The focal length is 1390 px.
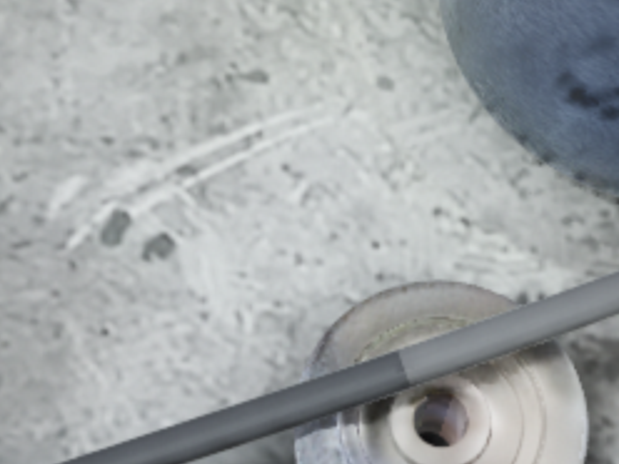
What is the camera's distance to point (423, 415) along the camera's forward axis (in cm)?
15.3

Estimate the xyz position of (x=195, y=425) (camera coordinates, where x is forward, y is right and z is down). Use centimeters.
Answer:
(13.9, -1.1, 1.9)

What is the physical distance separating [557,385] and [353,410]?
21mm

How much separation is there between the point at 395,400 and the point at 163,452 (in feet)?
0.081

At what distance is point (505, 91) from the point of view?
164mm

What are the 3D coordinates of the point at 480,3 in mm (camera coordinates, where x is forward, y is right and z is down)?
(155, 19, -25)

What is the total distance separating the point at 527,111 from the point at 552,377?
35 mm

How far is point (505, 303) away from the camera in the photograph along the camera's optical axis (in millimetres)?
147

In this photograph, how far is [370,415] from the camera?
145mm

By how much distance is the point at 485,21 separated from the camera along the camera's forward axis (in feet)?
0.512

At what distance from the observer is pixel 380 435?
145 millimetres

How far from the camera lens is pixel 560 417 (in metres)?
0.142

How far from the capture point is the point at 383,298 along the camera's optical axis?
0.147 m

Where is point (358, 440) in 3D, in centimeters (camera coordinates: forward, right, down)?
(14.3, 0.5, 2.2)

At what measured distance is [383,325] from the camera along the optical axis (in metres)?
0.146
